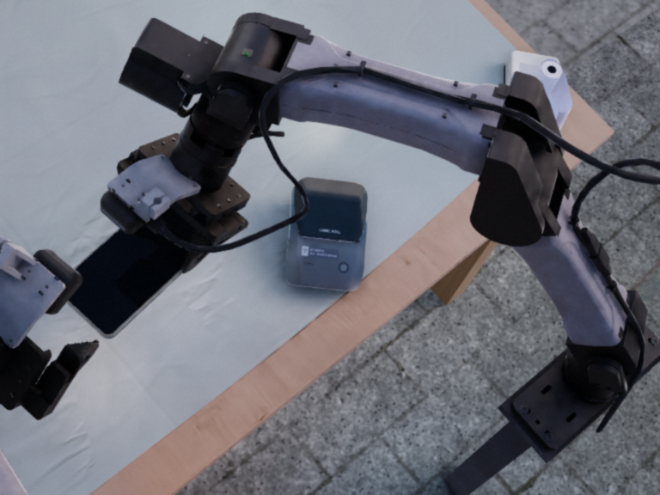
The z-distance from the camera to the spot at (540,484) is 1.67 m.
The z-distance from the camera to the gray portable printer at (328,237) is 1.16 m.
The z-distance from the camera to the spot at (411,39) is 1.36 m.
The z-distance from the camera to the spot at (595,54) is 2.08 m.
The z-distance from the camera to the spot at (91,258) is 1.03 m.
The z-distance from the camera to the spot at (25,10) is 1.28 m.
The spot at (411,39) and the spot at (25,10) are 0.49 m apart.
